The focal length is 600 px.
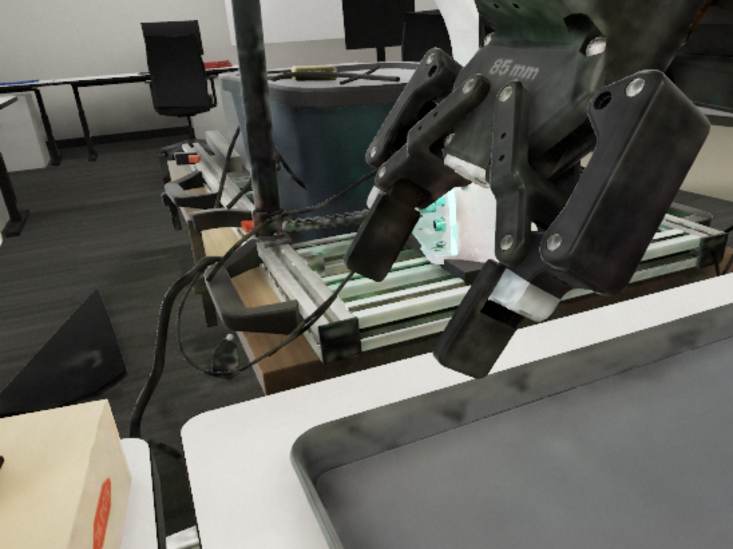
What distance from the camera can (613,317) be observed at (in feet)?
1.662

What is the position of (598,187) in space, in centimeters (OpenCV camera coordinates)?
(6.3, -2.3, 16.3)

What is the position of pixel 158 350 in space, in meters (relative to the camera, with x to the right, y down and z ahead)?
(-0.265, 0.098, 0.777)

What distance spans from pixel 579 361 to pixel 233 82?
709 millimetres

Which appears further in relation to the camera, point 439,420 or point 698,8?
point 439,420

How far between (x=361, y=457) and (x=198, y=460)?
10.2 cm

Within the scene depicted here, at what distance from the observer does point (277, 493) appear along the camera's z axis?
33.6 centimetres

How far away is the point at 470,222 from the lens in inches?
25.12

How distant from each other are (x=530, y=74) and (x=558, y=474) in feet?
0.720

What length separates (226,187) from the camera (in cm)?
111.1

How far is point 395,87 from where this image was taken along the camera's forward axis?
75.5 centimetres

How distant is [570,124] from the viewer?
0.193 meters

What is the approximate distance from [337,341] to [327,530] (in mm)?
295

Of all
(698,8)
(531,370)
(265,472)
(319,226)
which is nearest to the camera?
(698,8)

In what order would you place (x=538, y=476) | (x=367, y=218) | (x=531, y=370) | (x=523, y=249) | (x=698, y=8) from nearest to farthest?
(x=523, y=249), (x=698, y=8), (x=367, y=218), (x=538, y=476), (x=531, y=370)

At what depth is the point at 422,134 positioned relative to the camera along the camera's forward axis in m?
0.247

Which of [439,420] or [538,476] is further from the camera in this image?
[439,420]

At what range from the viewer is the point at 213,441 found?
38.7 cm

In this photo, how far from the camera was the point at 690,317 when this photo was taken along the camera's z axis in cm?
44.3

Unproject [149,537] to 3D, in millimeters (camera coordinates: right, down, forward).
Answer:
(-118, 143, 324)

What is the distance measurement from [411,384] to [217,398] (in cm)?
153.9

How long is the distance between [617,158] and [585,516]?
0.209 metres

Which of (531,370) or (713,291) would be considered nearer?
(531,370)
